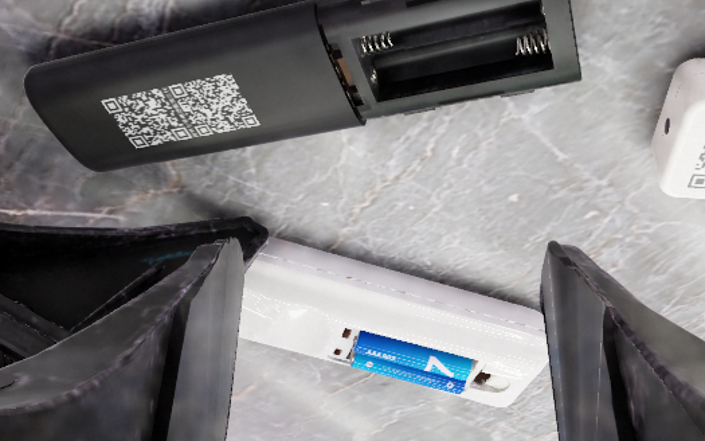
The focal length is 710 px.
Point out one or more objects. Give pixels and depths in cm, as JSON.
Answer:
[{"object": "black remote control", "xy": [187, 110], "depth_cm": 19.7}]

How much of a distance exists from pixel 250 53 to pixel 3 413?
135mm

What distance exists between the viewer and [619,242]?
0.238m

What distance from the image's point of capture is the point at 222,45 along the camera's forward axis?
0.181 meters

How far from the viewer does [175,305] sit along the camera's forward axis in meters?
0.104

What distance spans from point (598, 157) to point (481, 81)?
0.179 ft

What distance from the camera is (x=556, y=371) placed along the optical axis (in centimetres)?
13.4

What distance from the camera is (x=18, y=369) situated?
82 mm

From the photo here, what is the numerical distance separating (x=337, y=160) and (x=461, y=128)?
0.042 meters

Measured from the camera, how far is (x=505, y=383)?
0.271m

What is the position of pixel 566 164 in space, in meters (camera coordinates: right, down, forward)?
(0.066, -0.018, 0.215)

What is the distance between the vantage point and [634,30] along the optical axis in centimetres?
17.8

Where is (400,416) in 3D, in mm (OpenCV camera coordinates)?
(24, 92, 347)

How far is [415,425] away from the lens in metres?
0.353
